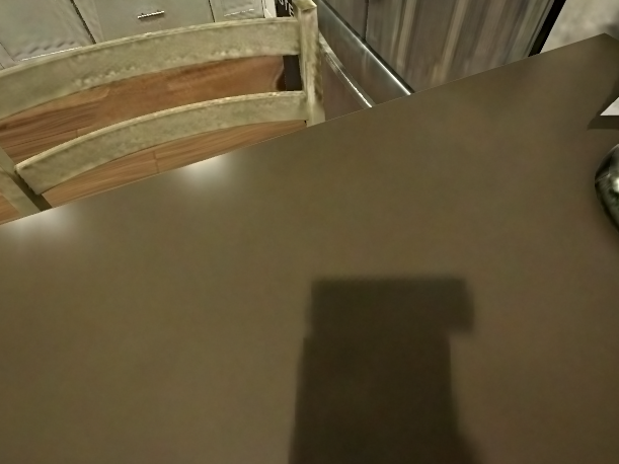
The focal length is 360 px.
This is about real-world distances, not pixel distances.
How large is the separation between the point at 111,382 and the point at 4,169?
1.116 feet

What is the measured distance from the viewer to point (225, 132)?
67.48 inches

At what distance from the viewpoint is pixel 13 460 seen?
0.211 meters

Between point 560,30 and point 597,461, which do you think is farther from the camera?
point 560,30

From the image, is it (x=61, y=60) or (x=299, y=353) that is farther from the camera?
(x=61, y=60)

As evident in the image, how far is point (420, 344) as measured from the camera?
233mm

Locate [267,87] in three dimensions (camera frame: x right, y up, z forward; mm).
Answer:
(-216, 763, 1894)

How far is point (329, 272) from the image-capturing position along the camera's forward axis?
10.44 inches

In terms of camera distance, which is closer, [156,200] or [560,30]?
[156,200]

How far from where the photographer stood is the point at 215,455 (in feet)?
0.679

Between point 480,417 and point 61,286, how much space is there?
0.292 m

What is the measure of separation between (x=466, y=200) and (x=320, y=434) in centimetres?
20.6

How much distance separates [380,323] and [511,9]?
19.41 inches

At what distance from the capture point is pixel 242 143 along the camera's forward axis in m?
1.667

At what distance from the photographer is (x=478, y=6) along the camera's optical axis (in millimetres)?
525

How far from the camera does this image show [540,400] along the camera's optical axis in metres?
0.212

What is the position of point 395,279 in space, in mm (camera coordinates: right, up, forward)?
(62, -34, 259)
